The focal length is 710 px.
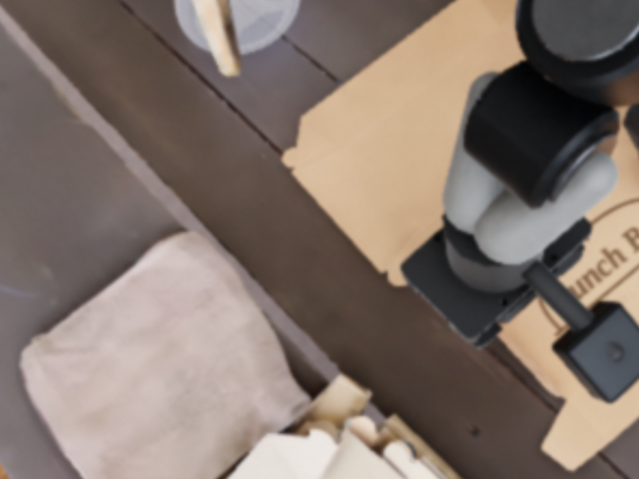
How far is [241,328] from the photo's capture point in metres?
0.544

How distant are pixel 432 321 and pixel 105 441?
261mm

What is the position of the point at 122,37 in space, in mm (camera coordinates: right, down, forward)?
(-193, -196, 713)

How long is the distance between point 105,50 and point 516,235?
503 mm

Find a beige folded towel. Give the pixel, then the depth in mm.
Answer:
[167,363], 540 mm

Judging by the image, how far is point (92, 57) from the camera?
70.9cm

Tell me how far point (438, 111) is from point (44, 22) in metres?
0.417

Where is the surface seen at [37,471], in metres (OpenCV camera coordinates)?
(-0.218, 0.180, 0.544)

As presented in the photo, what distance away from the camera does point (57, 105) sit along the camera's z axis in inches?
27.22

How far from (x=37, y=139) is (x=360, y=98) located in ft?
1.003

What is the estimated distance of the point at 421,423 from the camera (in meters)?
0.506

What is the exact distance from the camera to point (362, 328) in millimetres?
544

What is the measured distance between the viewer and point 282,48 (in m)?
0.670

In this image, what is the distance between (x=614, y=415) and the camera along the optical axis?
19.01 inches

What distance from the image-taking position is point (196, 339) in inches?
21.46
